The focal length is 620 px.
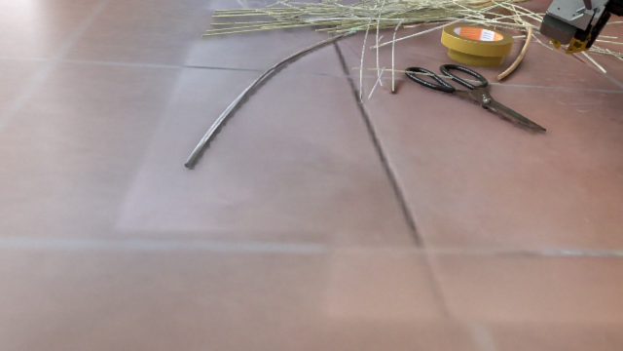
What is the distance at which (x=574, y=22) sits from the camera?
748mm

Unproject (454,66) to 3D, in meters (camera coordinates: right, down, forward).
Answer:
(0.208, -0.158, 0.897)

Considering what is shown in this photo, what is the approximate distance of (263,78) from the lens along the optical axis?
0.789 meters

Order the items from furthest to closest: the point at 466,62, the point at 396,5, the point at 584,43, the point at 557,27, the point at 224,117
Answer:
1. the point at 396,5
2. the point at 466,62
3. the point at 584,43
4. the point at 557,27
5. the point at 224,117

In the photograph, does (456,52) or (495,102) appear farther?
(456,52)

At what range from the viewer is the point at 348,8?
106.6 centimetres

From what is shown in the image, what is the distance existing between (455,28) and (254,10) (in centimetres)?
35.0

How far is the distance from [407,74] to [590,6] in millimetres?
239

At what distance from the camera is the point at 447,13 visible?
116.4cm

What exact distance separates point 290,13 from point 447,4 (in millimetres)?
323

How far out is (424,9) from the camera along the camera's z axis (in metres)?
1.143

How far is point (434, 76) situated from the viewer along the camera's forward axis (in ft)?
2.776

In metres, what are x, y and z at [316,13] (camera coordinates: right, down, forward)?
(0.009, -0.285, 1.084)

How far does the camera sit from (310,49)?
3.025 ft

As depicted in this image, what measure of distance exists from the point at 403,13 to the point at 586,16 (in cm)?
44.4

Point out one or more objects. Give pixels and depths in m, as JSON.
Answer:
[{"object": "yellow tape roll", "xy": [489, 42], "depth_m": 0.911}, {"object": "thin cane strip", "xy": [236, 101], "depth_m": 0.706}, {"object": "black handled scissors", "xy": [478, 97], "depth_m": 0.783}, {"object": "beige cane", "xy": [504, 73], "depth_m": 0.888}]

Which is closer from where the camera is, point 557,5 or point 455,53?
point 557,5

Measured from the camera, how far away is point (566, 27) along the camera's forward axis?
0.757m
